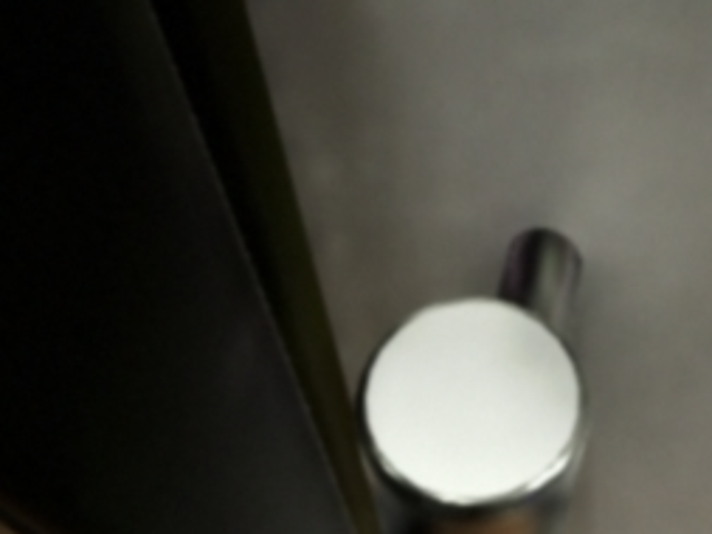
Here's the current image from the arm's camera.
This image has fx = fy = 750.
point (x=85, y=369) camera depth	7.4 cm
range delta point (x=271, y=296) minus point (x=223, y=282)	2.1 cm
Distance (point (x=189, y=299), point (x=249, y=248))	2.0 cm
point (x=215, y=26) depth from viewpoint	8.5 cm
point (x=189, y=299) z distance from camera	8.7 cm
